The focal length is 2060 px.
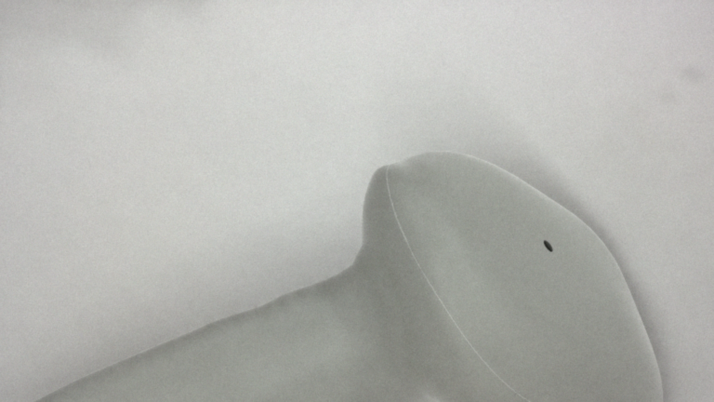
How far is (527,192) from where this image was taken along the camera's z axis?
45.4cm

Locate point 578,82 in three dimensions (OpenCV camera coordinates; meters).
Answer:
(0.056, -0.030, 0.525)

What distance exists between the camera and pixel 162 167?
0.524 metres

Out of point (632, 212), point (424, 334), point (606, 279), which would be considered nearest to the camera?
point (424, 334)

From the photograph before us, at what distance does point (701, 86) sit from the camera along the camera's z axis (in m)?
0.521

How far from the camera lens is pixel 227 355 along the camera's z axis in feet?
1.407

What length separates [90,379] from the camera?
43.7 centimetres

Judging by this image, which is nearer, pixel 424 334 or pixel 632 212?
pixel 424 334

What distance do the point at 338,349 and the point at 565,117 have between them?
0.397ft

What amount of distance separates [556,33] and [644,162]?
1.72 inches

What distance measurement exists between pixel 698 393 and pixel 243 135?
5.22 inches

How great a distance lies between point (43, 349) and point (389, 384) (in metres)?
0.110

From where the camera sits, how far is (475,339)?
16.17 inches

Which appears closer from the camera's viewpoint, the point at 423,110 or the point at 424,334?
the point at 424,334

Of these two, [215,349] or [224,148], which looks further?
[224,148]

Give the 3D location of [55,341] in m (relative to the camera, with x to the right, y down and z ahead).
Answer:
(-0.074, 0.034, 0.504)

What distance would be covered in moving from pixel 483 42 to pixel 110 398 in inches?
6.10

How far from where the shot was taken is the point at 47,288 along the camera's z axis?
20.13 inches

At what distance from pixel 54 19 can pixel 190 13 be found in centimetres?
3.6

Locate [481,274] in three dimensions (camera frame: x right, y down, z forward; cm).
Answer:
(2.5, 1.5, 41.0)

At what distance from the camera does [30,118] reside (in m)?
0.534

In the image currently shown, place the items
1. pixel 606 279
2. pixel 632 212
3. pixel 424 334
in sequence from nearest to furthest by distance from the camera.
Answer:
1. pixel 424 334
2. pixel 606 279
3. pixel 632 212

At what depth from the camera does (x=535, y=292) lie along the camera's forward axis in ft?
1.385
